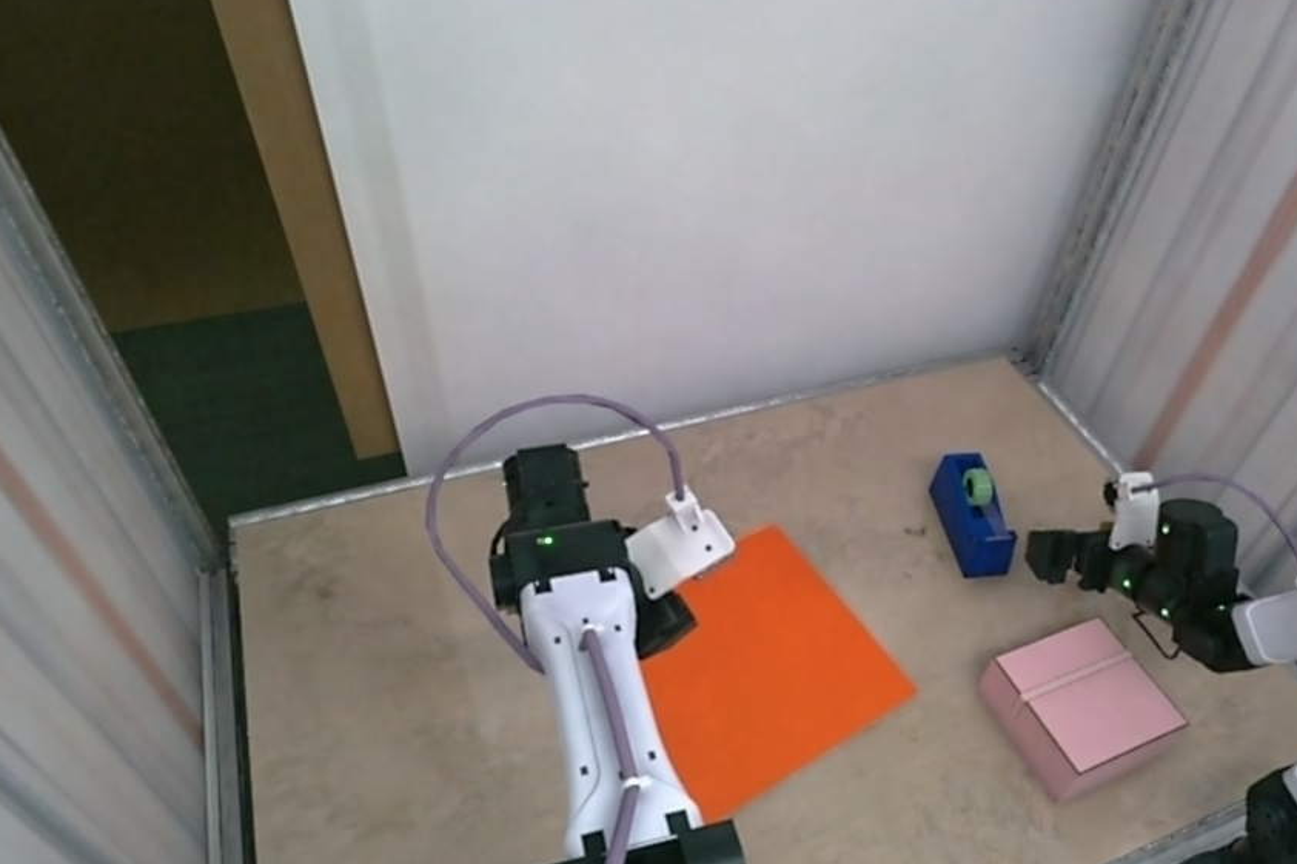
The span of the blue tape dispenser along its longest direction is 16.3 cm.
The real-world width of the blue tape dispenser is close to 7.7 cm.
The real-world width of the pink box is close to 15.7 cm.
